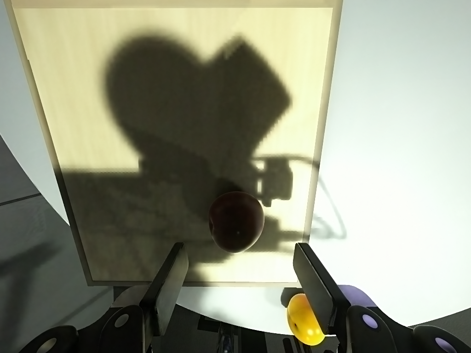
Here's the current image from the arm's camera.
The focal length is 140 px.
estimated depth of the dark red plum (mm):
106
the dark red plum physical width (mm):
51
